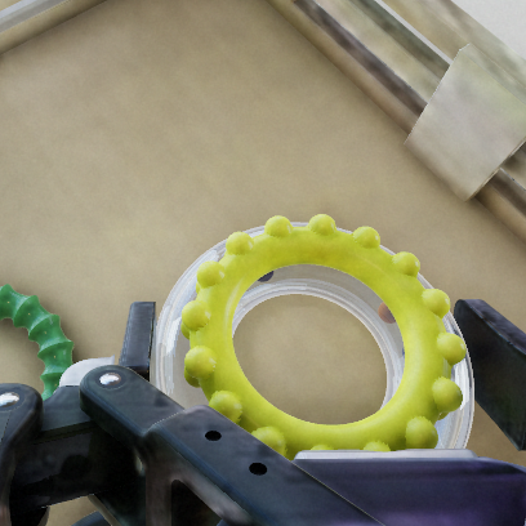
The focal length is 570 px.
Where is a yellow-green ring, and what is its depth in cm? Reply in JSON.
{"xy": [217, 292], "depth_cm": 14.0}
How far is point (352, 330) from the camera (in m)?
0.184
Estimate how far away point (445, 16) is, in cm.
17.4
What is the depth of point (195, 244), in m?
0.197
